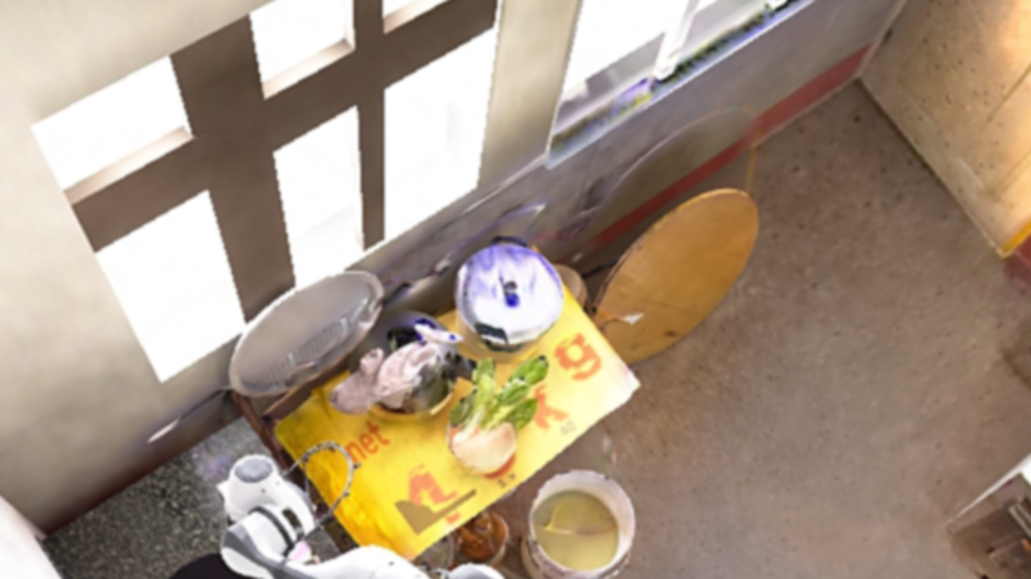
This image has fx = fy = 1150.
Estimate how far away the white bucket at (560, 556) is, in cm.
315.7
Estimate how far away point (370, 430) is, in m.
2.963
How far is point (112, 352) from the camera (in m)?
2.220
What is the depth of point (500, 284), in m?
2.930
